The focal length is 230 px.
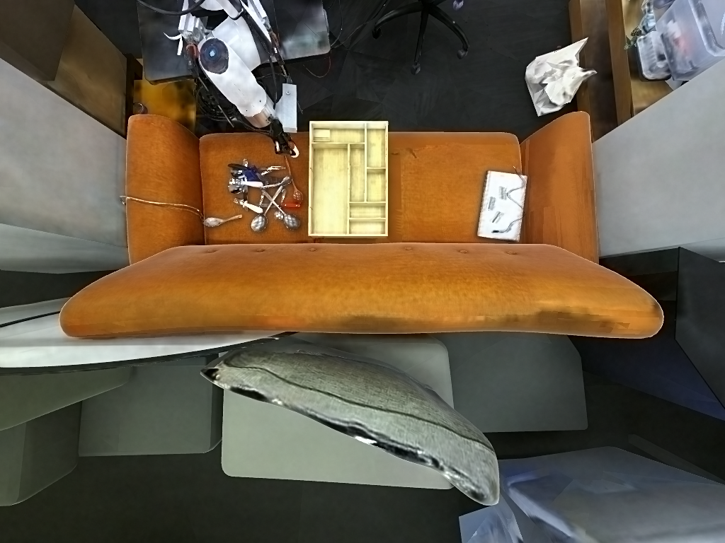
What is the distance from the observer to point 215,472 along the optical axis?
4.380ft

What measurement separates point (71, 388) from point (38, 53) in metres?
1.386

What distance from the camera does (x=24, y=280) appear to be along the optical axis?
1.425 meters

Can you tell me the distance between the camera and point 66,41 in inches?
45.07

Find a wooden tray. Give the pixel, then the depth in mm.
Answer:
(334, 213), 919 mm

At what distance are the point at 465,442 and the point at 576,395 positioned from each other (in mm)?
976

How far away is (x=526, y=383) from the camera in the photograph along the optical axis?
1051 millimetres

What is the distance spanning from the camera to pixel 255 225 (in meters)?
1.026

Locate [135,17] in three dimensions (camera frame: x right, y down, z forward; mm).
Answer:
(-1551, -1740, 1591)

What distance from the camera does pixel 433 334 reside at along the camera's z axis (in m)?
1.067

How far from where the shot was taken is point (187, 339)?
0.603 meters

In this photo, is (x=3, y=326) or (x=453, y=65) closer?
(x=3, y=326)

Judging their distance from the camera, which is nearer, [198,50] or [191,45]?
[198,50]

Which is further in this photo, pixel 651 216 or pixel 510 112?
pixel 510 112

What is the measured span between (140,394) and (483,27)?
112.13 inches

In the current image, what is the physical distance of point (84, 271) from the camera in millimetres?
1406

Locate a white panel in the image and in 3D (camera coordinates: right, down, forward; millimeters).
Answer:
(507, 211), at (644, -265, 1030)

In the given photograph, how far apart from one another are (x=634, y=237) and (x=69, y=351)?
165.9 centimetres

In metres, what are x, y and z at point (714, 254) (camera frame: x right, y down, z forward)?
(1.398, -0.069, 0.923)
